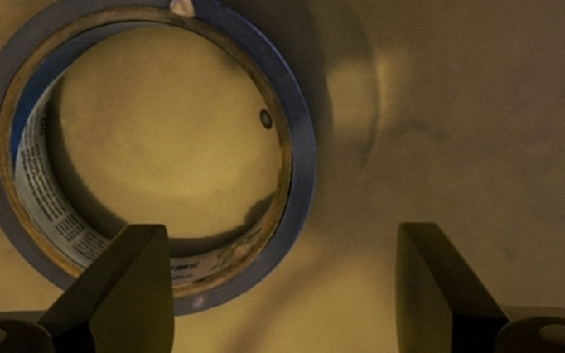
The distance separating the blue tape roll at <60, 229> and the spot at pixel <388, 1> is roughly 4.7 inches.
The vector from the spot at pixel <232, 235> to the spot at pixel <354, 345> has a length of 2.3 inches.
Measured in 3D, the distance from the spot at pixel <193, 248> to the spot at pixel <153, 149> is 1.4 inches.
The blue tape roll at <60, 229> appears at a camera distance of 7.0 inches.
